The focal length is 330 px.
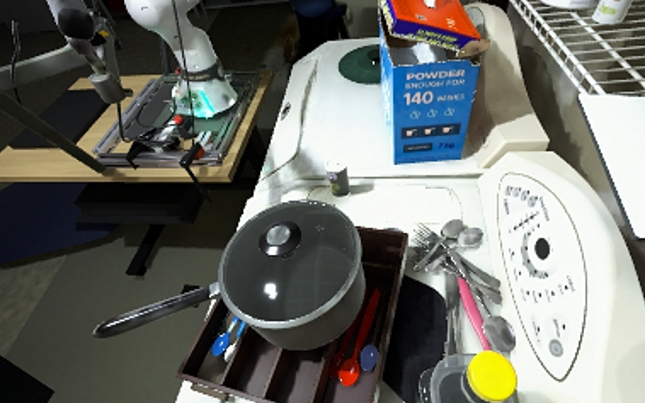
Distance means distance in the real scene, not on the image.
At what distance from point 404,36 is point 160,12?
2.160 feet

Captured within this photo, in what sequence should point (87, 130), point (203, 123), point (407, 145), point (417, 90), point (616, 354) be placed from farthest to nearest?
point (87, 130) > point (203, 123) > point (407, 145) > point (417, 90) > point (616, 354)

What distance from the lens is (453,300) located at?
1.773ft

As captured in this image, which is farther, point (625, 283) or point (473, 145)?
point (473, 145)

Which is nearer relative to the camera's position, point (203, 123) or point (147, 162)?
point (147, 162)

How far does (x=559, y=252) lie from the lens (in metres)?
0.449

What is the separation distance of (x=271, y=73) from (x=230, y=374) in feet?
3.861

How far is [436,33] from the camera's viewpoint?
540mm

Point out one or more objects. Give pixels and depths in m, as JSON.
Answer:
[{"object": "transparent container", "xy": [455, 397], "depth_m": 0.308}, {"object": "blue laundry powder box", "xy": [428, 116], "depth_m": 0.664}]

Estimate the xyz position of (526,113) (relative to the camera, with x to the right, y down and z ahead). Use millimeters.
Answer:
(468, -202, 710)

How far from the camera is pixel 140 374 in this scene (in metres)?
1.475

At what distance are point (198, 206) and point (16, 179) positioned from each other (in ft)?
1.838

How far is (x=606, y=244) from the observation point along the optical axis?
15.58 inches

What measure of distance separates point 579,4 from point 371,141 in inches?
18.73

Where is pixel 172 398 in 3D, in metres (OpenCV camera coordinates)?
(-0.588, 0.792, 1.390)

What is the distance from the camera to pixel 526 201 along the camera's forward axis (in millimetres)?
536

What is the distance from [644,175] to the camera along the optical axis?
271mm

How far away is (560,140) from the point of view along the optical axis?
990mm
